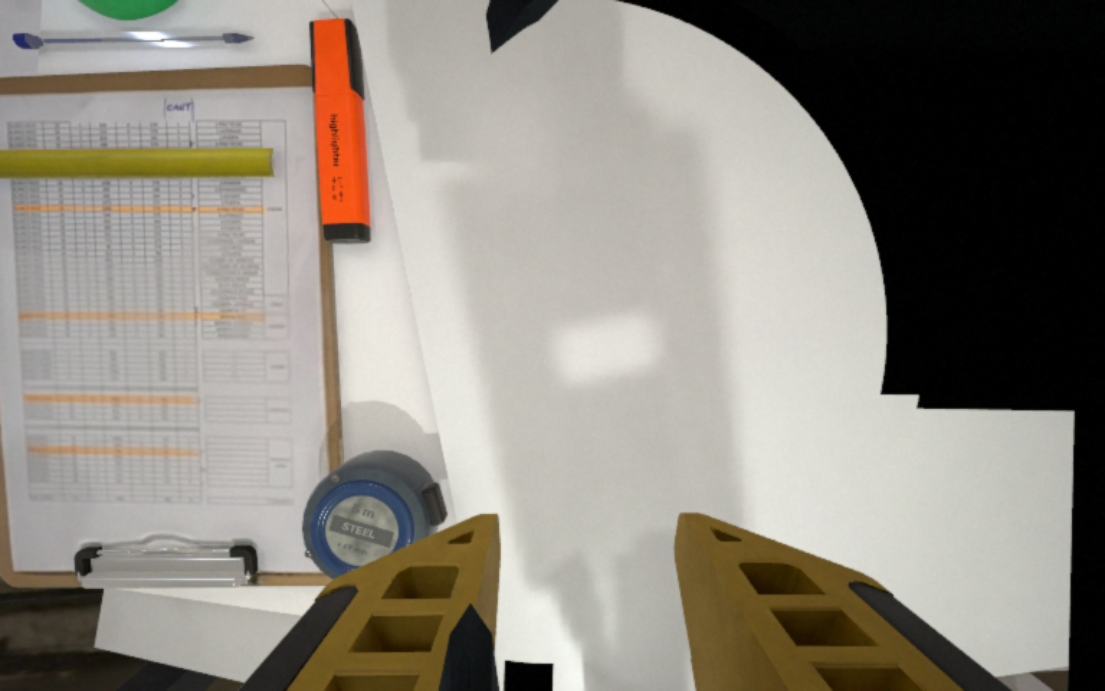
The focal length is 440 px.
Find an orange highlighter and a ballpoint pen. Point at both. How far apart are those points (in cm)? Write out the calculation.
Orange highlighter: at (347, 127), depth ~ 24.9 cm
Ballpoint pen: at (65, 38), depth ~ 26.0 cm
Difference in the image plane ~ 18.1 cm
Depth difference = 26.0 - 24.9 = 1.1 cm
Total distance = sqrt(difference in the image plane**2 + depth difference**2) = sqrt(18.1**2 + 1.1**2) = 18.1 cm
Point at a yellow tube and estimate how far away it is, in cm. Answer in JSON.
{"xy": [200, 157], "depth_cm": 26.0}
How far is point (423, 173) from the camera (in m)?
0.25
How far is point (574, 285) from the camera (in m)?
0.25
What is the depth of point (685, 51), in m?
0.24
